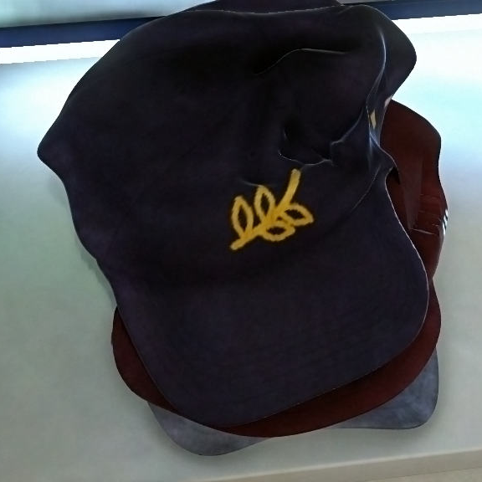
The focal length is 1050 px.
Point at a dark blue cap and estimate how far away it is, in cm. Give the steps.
Position in the image: (254, 185)
Edge pixels: (181, 10), (362, 376)
Size in the image = √((362 − 181)² + (376 − 10)²) = 408 px
Physical size ≈ 22.2 cm
Distance from the camera = focal length × physical size / size in the image = 1050 × 22.2 / 408 = 57.1 cm
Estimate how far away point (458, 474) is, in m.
0.594
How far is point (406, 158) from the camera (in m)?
0.627
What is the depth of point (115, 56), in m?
0.577
